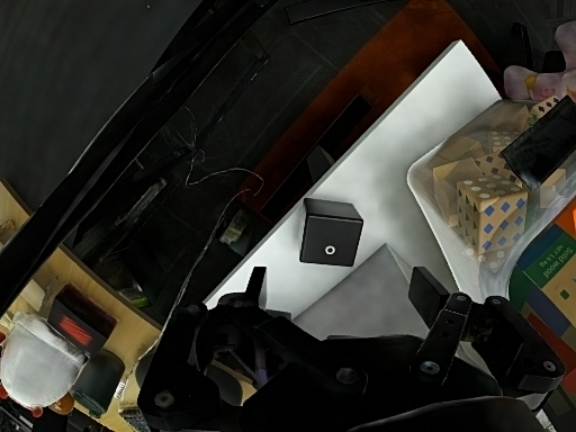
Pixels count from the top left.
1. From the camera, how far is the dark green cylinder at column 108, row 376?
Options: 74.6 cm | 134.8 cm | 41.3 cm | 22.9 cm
41.3 cm
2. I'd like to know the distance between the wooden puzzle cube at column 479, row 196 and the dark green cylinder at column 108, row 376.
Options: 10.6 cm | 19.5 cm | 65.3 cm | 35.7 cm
65.3 cm
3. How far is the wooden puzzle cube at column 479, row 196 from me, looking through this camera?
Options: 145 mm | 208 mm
208 mm
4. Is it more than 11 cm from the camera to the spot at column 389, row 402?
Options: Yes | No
No
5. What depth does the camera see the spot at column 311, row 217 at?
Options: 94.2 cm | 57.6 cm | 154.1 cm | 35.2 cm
35.2 cm
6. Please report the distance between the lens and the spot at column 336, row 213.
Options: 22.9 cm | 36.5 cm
36.5 cm
